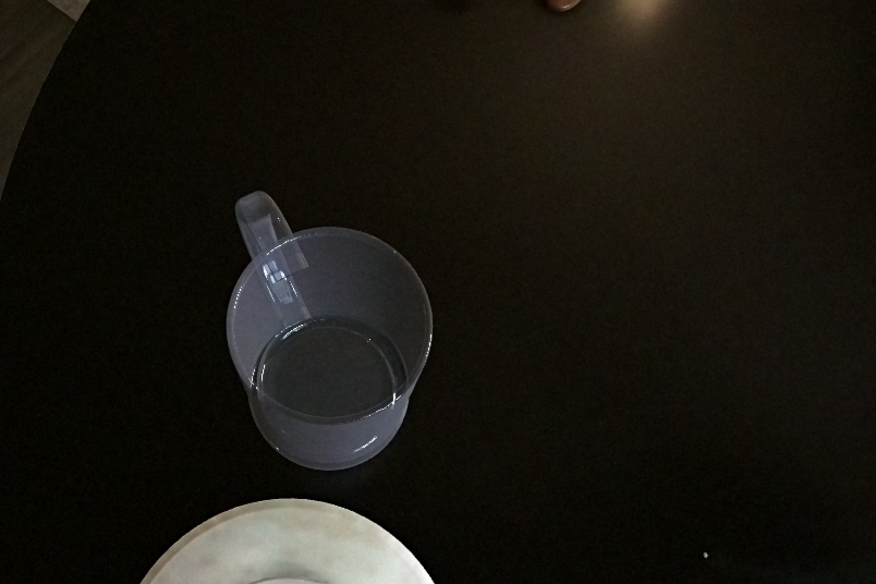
Query: To grasp the clear mug at (330, 321), what opening width is needed?
A: 4.2 cm
B: 8.5 cm
Result: B
Query: How far back from the lens is the clear mug at (330, 321)?
A: 28.9 cm
B: 112.3 cm
C: 71.5 cm
D: 45.5 cm
Result: D
